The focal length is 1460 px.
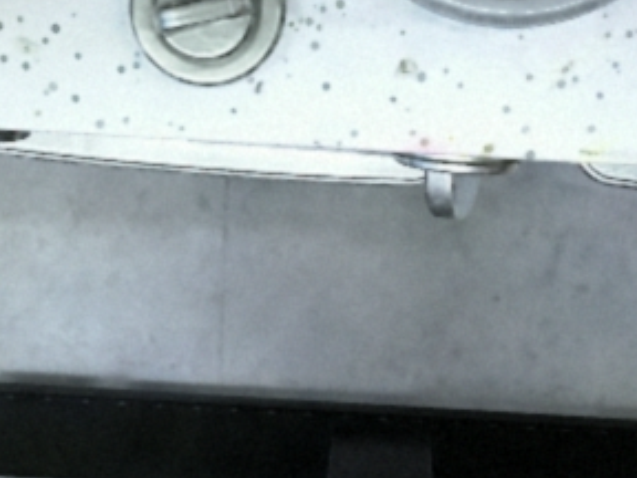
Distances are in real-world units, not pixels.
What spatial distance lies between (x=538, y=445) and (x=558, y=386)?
5.4 cm

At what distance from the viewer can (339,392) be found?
44.43 inches

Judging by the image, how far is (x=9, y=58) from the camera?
515 mm

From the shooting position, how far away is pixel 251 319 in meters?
1.120

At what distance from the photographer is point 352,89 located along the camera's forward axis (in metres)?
0.511

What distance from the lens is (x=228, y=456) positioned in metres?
1.104

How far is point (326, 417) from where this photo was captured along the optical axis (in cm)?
109.4

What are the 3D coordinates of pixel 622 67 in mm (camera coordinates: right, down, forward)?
(105, -59, 505)

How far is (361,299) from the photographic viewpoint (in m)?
1.112

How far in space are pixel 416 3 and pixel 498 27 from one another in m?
0.029

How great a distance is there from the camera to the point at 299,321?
44.03 inches

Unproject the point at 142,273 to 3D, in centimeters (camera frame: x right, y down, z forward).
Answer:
(-13.4, 2.6, 111.6)
